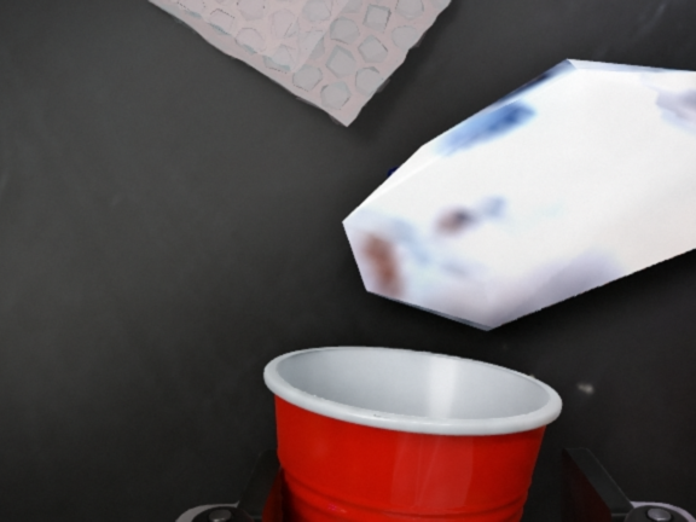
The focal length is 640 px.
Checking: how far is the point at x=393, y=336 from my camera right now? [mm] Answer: 206 millimetres
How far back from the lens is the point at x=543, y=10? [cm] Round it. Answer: 22 centimetres
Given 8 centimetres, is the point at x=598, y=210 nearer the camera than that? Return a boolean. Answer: false
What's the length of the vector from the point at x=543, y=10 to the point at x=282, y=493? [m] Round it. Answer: 0.18 metres
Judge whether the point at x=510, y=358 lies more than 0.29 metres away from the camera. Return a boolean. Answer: false
